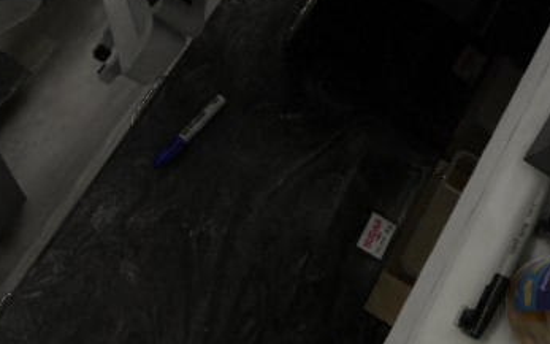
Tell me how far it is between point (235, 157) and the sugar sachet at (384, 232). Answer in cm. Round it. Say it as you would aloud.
Twenty-four centimetres.
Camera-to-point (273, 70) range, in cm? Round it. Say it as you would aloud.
One hundred sixteen centimetres.
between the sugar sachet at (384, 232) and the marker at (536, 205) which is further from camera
The sugar sachet.
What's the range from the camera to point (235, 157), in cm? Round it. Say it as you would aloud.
One hundred thirteen centimetres.
